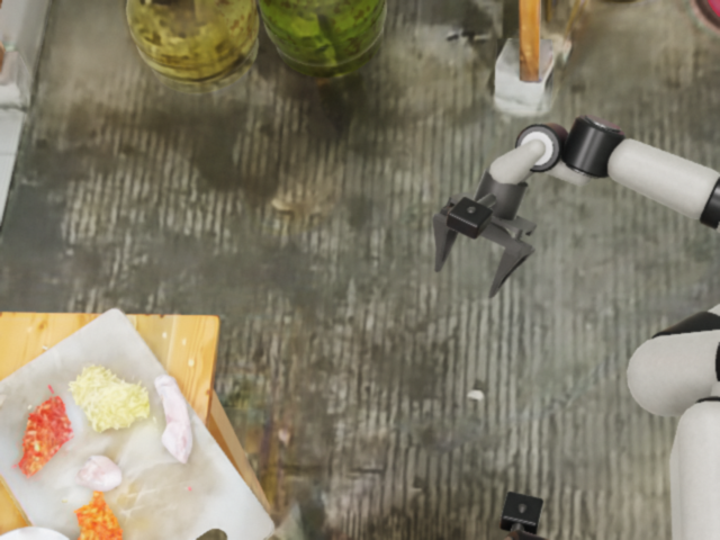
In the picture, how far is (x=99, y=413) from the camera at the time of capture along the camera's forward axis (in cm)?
188.3

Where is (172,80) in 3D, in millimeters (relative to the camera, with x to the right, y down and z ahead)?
(-398, -403, 3030)

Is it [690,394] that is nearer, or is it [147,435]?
[690,394]

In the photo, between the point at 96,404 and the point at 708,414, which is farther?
the point at 96,404

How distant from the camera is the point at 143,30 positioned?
2.928 meters

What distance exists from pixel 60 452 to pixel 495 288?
61.3cm

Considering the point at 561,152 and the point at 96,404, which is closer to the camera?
the point at 561,152

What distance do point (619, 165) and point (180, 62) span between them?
1.486 m

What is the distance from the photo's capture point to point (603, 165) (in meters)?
1.674

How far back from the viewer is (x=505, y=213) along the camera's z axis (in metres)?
1.731

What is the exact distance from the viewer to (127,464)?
1.857m

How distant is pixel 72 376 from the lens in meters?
1.925

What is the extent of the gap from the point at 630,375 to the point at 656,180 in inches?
11.54

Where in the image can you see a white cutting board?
(145, 478)

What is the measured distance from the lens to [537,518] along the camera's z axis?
1580 mm

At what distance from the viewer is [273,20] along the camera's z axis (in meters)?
2.922

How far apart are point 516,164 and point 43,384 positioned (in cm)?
71.2

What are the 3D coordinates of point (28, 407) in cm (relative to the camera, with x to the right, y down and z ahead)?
(-44.3, 18.4, 190.7)
